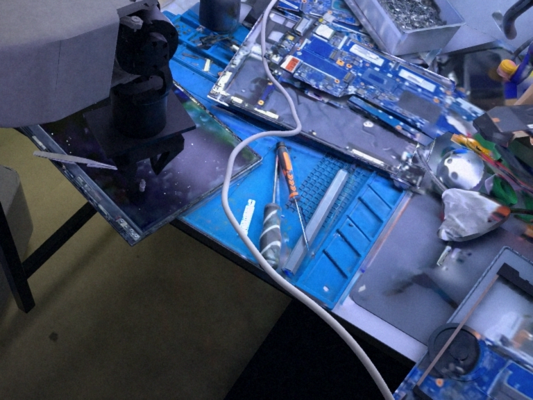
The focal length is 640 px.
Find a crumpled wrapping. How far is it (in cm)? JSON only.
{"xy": [482, 210], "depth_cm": 80.4}
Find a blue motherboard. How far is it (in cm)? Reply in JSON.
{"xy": [338, 69], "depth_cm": 92.1}
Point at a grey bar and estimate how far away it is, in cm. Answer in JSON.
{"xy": [325, 204], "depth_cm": 80.4}
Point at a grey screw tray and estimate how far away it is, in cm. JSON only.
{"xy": [427, 42], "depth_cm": 97.0}
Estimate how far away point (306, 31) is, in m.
0.950
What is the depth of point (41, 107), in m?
0.520
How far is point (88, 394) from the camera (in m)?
1.399
